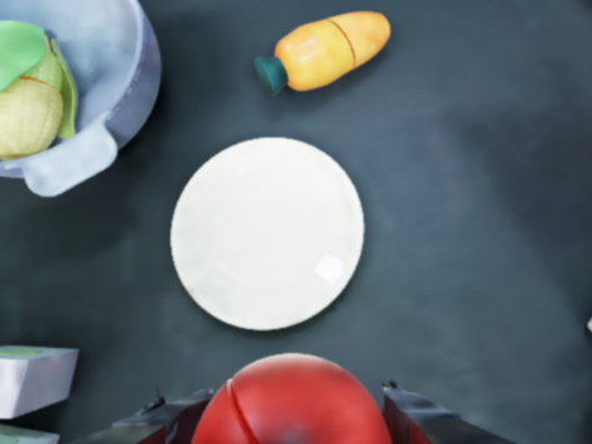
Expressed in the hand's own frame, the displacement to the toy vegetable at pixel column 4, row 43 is one hundred fifty-seven millimetres to the left, one hundred twenty-four millimetres up and one hundred two millimetres forward.
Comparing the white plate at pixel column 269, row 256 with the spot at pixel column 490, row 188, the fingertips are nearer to the white plate.
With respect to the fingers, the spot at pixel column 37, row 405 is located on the left.
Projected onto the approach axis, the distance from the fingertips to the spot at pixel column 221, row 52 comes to one hundred fifty-three millimetres.
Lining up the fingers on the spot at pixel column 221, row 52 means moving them sixty-three millimetres to the left and one hundred twenty-nine millimetres up.
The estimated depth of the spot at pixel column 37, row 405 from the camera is one hundred seventy-three millimetres.
